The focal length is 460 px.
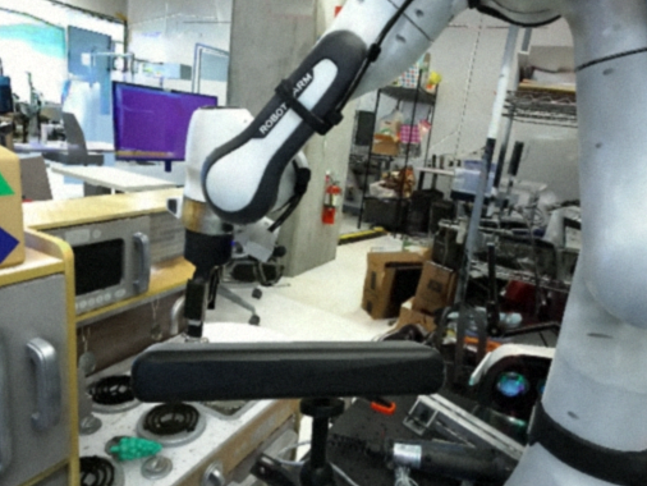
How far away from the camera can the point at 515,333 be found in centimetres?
90.1

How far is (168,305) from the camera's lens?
1234 mm

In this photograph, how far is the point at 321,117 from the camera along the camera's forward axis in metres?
0.506

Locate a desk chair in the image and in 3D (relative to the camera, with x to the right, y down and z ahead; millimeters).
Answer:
(244, 303), at (-461, 354, 2695)

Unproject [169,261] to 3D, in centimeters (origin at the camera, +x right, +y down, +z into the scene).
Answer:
(-38.5, 4.6, 114.9)

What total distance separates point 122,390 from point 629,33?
3.490 ft

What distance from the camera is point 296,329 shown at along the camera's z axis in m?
2.707

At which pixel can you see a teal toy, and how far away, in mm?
[148,448], 833 mm

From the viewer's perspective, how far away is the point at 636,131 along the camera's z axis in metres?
0.420

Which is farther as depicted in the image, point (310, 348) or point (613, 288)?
point (613, 288)

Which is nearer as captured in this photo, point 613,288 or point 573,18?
point 613,288

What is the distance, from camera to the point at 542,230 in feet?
6.159

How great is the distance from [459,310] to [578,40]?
1259 millimetres

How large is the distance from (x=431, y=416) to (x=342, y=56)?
0.582 metres

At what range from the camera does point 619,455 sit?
1.544 feet

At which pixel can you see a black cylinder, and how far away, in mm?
(491, 475), 628 mm

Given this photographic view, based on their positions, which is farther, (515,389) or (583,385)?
(515,389)

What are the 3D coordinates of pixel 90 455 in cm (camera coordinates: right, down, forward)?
(-41.3, 37.6, 81.1)

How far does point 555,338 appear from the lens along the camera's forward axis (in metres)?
1.858

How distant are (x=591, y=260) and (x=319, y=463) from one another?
31.1cm
